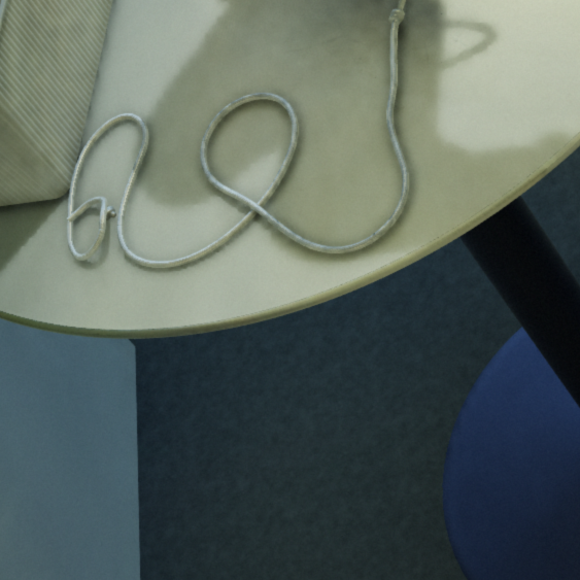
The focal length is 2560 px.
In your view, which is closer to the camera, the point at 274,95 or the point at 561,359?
the point at 274,95

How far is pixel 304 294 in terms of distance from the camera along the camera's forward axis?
2.00 meters

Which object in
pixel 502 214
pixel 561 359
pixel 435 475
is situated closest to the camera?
pixel 502 214

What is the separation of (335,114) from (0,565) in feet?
3.42

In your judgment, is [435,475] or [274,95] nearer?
[274,95]

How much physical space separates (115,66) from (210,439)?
122.1cm

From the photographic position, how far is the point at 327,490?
3254 mm

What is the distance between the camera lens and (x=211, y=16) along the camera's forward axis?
86.66 inches

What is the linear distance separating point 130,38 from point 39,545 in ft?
3.24

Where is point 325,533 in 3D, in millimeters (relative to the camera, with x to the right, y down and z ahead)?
(44, 306, 3221)

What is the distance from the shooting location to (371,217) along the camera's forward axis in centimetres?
200.7

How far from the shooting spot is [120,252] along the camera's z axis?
82.81 inches

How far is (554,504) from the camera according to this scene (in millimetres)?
3078

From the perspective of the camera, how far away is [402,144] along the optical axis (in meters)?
2.03

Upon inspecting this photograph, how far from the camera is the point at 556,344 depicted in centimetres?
281.1

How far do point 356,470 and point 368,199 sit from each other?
1.27m

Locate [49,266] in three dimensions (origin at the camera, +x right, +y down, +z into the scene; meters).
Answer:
(-0.199, -0.020, 2.130)
